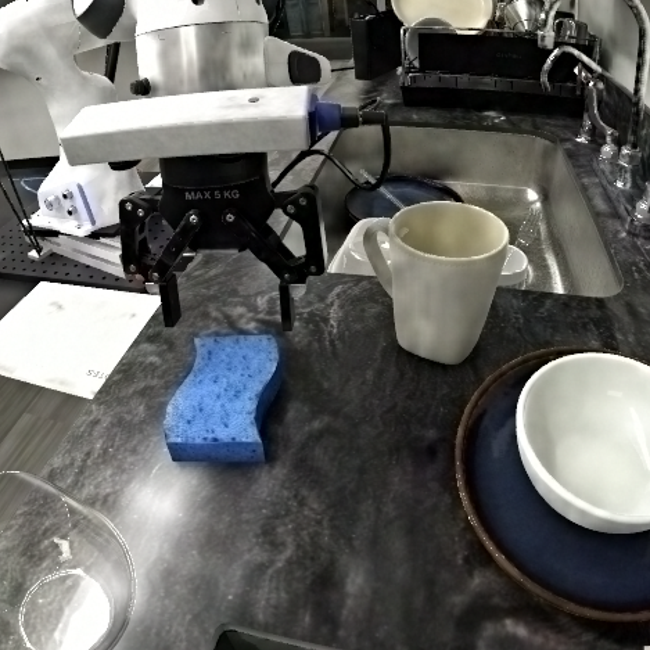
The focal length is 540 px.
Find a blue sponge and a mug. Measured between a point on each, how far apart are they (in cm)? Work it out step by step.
Blue sponge: pixel (240, 372), depth ≈ 41.7 cm
Mug: pixel (438, 237), depth ≈ 44.1 cm
Gap in the image plane ≈ 20.1 cm
Depth gap = 44.1 - 41.7 = 2.4 cm
Distance = √(gap in the image plane² + depth gap²) = √(20.1² + 2.4²) = 20.2 cm
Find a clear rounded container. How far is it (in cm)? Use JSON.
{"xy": [24, 610], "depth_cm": 20.2}
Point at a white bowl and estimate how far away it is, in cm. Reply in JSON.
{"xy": [592, 428], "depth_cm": 32.4}
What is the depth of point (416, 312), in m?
0.40
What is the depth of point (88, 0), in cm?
32.9
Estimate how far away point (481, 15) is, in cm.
96.7
